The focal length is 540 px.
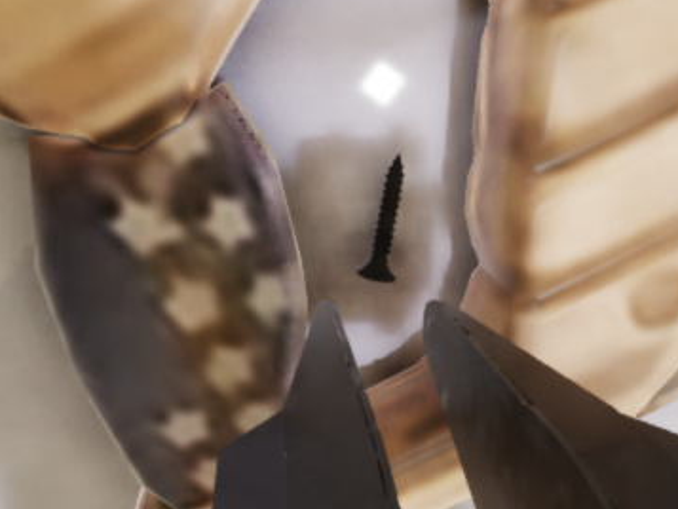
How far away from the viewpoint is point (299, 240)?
0.352 feet

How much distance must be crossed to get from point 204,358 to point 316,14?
0.061 m

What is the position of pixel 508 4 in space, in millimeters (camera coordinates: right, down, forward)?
(25, -38, 83)

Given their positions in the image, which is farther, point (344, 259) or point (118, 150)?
point (344, 259)

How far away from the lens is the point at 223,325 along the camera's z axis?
8.1 cm

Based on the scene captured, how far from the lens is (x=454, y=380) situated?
0.210ft

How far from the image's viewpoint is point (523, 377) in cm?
5.2

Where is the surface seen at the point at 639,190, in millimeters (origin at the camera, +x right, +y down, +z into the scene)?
(43, -10, 85)

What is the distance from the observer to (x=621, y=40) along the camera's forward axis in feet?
0.251

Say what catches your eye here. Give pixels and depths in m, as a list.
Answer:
- black screw [382, 272]: 0.105 m

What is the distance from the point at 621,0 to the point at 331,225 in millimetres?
57

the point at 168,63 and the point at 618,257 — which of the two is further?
the point at 618,257

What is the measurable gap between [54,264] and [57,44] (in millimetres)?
31

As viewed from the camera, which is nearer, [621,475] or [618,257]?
[621,475]

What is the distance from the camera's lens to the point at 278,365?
85 mm

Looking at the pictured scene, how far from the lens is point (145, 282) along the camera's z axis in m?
0.077

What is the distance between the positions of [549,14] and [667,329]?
0.177 feet

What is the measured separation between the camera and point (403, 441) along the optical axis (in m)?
0.100
